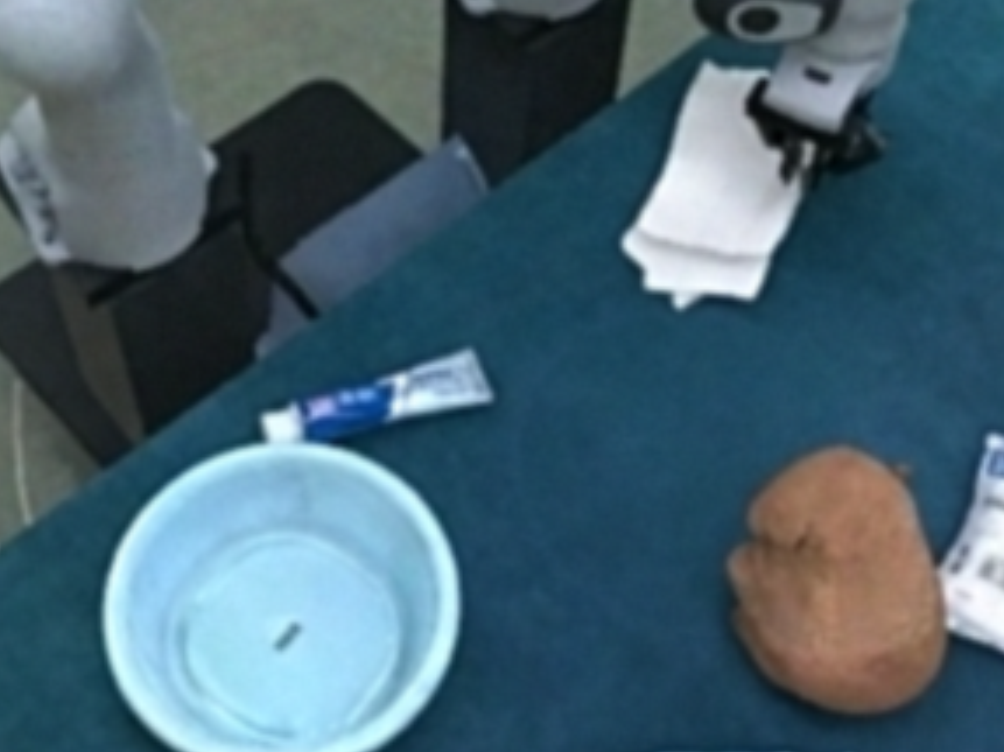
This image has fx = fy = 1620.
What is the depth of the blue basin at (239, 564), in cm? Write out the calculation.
True span ≈ 25.9 cm
Edges: (105, 610), (457, 610)
Apparent span = 457 − 105 = 352 px
Distance from the camera = focal length × true span / apparent span = 1620 × 25.9 / 352 = 119.2 cm
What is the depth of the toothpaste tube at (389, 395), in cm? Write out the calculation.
True span ≈ 17.4 cm
Edges: (290, 419), (482, 374)
Apparent span = √((482 − 290)² + (419 − 374)²) = 197 px
Distance from the camera = focal length × true span / apparent span = 1620 × 17.4 / 197 = 143.1 cm
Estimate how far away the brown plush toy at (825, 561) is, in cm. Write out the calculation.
True span ≈ 19.4 cm
Edges: (799, 458), (865, 713)
Apparent span = √((865 − 799)² + (713 − 458)²) = 263 px
Distance from the camera = focal length × true span / apparent span = 1620 × 19.4 / 263 = 119.5 cm
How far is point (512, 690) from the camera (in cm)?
125.2
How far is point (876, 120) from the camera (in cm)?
158.7
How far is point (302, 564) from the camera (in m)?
1.309
